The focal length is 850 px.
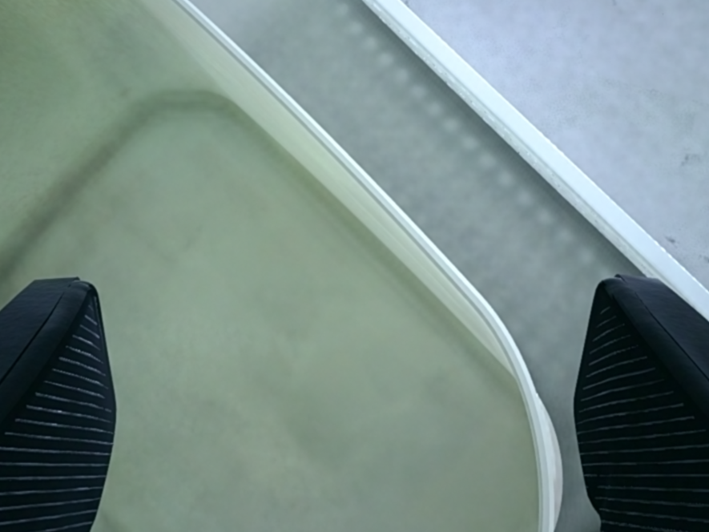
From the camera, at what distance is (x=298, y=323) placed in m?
0.309

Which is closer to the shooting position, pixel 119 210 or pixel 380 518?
pixel 380 518

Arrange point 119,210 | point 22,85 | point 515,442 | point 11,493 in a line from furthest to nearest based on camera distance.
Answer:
point 119,210 > point 22,85 > point 515,442 > point 11,493

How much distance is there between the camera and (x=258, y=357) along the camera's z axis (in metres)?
0.311

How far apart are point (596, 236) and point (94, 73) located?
7.47 inches

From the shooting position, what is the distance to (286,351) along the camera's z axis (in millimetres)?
308

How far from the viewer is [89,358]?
0.284ft

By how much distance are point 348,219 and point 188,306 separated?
0.233 ft

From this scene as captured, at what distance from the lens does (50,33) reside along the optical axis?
289mm

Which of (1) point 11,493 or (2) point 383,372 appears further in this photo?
(2) point 383,372

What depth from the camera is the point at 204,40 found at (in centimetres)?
20.3

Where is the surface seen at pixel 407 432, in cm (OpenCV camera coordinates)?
(1.8, 5.6, 28.8)

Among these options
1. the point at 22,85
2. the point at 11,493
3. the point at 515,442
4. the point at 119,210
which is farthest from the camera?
the point at 119,210

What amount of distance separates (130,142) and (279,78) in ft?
0.224

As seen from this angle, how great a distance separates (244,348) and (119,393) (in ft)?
0.181

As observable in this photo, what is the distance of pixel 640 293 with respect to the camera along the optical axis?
8.7cm

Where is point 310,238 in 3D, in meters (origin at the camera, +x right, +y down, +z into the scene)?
(-0.016, -0.010, 0.314)

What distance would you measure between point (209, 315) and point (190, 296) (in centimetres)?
1.1

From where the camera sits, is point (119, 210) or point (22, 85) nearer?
point (22, 85)

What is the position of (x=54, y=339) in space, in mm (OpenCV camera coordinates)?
(-28, 7, 78)

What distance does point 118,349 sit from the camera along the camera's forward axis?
0.330 metres

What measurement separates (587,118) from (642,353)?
0.224m

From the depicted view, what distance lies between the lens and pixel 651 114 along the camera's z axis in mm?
283
